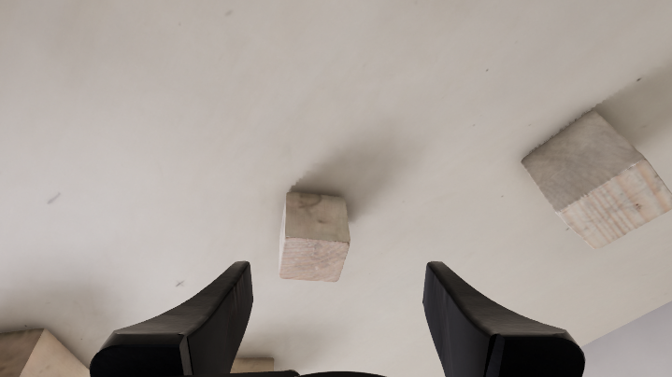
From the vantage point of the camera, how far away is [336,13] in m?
0.196

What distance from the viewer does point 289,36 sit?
20.2 cm

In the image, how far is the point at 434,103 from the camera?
23.1cm

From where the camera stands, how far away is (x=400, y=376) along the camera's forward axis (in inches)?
17.32

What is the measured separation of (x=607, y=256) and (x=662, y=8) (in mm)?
198

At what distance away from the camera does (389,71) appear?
0.217 metres

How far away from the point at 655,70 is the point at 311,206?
207mm

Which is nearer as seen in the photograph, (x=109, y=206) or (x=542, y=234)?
(x=109, y=206)

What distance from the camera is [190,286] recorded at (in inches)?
12.57

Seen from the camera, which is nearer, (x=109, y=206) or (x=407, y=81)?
(x=407, y=81)

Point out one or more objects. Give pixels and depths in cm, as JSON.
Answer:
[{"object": "wooden cube", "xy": [328, 233], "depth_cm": 24.1}]

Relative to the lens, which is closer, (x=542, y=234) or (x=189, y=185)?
(x=189, y=185)

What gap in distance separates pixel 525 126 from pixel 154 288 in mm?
286

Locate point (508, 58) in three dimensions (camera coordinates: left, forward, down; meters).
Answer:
(-0.091, 0.217, -0.068)

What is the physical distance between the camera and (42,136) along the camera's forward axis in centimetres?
22.7

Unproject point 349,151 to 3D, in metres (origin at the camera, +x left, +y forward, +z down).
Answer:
(-0.008, 0.248, -0.022)

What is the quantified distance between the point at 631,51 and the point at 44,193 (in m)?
0.344

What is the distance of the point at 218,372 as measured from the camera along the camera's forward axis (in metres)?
0.134
